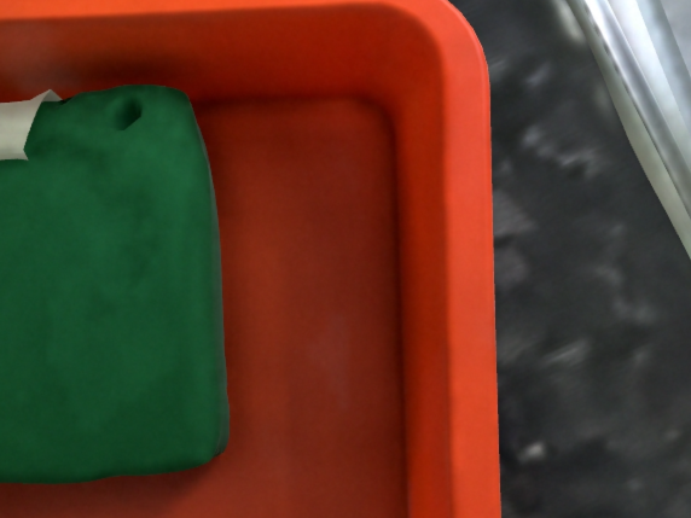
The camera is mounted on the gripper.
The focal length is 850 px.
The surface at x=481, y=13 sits 26.2cm from the camera.
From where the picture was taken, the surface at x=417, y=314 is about 23.2cm away.
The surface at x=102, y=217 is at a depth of 21.1cm.
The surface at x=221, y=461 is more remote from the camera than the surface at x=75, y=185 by 4.5cm.
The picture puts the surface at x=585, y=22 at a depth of 26.0cm.
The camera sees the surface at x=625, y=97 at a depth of 26.0cm.
